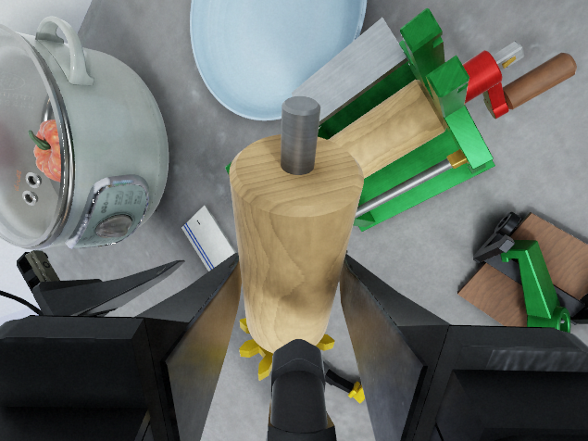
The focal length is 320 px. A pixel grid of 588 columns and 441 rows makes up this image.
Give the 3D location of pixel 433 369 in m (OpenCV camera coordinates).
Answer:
(0.029, 0.031, 0.065)

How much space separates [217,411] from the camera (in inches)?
18.83

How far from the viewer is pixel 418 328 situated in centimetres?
7.1

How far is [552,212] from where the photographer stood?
0.257 m

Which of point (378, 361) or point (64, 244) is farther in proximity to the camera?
point (64, 244)

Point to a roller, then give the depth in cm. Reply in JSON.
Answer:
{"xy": [294, 236], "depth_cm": 8.6}

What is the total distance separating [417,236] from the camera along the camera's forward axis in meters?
0.307

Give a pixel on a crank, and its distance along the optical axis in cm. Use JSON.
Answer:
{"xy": [482, 77], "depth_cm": 18.9}

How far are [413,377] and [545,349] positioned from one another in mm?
26

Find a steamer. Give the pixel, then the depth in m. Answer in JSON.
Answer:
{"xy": [126, 140], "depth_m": 0.350}

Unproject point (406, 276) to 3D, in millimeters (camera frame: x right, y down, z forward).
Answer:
(113, 56, 318)

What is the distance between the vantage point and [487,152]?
18.4cm

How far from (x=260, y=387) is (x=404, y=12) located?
1.509ft

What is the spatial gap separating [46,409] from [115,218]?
34.1 centimetres

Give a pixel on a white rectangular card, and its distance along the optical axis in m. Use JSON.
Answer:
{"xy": [214, 246], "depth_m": 0.419}

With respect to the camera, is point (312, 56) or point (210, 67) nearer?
point (312, 56)

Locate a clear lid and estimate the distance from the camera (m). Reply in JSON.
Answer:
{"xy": [5, 174], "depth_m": 0.320}

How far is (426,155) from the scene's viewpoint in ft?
0.925

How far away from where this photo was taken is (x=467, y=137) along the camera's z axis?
18.2 centimetres

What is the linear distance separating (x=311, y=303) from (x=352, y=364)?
29.0 cm

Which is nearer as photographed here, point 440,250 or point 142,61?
point 440,250

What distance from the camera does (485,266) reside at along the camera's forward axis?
10.95 inches
